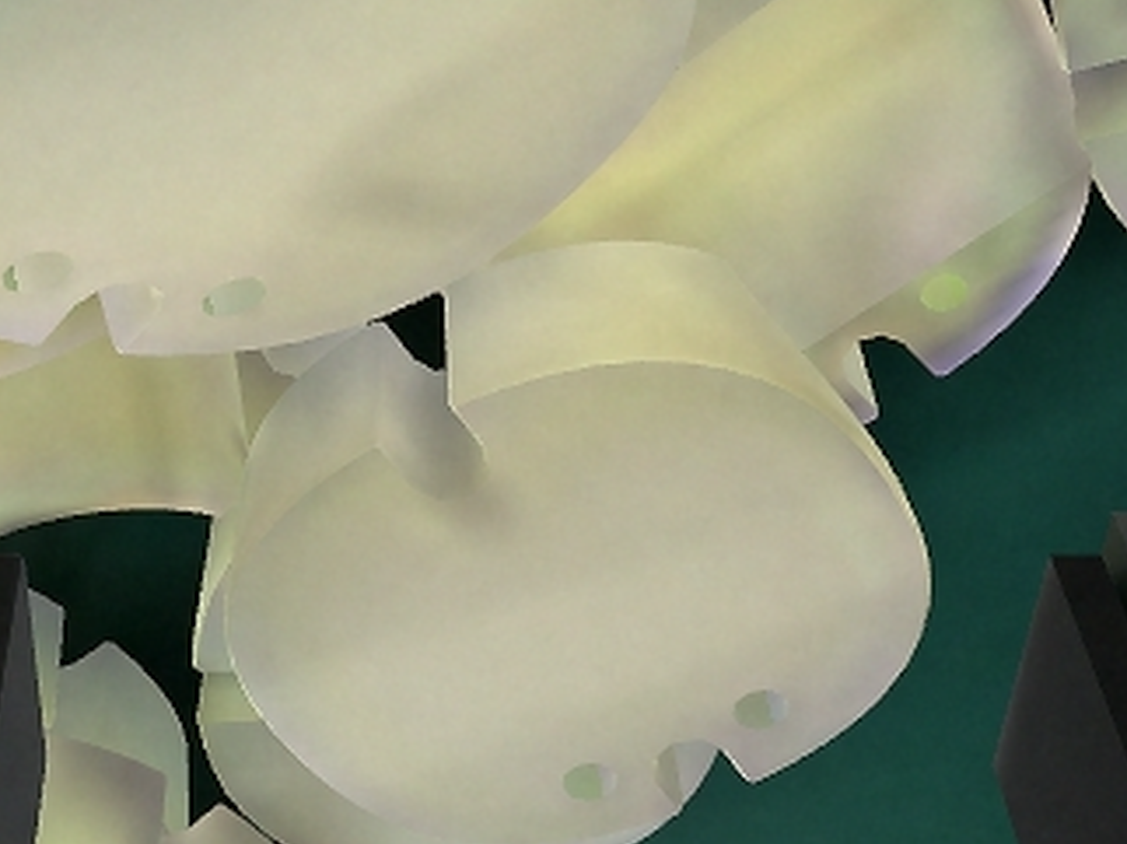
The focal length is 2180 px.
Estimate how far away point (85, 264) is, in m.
0.071
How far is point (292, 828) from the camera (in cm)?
10.8
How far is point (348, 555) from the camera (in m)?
0.086
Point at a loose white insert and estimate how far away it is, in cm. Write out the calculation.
Location: (379, 572)
Opposite edges: (259, 711), (846, 405)
Span in the image = √((846 - 259)² + (711 - 405)²) = 662 px
Actual span ≈ 2.7 cm
Distance from the camera = focal length · actual span / span in the image = 2180 · 2.7 / 662 = 8.9 cm
